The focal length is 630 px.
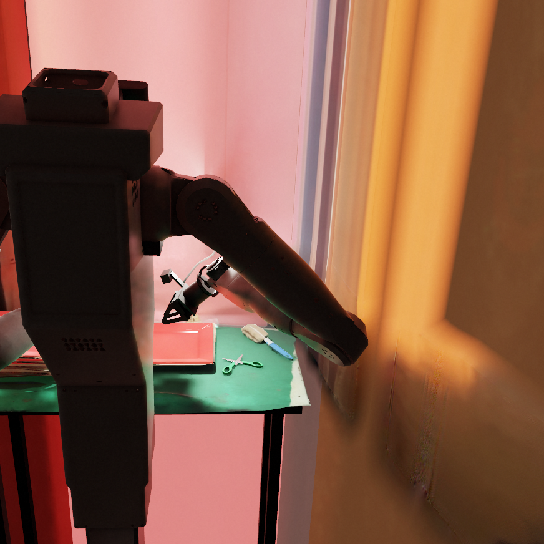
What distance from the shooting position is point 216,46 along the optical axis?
5.860ft

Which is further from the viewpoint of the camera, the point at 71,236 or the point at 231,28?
the point at 231,28

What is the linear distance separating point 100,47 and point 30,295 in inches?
39.28

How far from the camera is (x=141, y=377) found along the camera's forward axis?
1.298 metres

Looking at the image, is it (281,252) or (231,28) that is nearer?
(281,252)

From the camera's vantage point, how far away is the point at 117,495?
143.7 cm

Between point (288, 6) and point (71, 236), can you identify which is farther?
point (288, 6)

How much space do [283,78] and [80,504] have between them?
4.071 feet

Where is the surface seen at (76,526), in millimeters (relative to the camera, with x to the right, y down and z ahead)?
(-454, 591, 1466)

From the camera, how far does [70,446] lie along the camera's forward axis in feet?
4.523

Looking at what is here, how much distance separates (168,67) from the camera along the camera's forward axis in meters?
1.808

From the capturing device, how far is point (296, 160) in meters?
1.908

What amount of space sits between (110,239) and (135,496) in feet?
2.280

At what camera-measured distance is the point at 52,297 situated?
3.518 feet

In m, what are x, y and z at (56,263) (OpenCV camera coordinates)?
(-0.356, -0.014, 1.051)

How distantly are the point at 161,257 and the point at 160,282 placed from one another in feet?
0.288

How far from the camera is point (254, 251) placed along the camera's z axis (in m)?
1.254
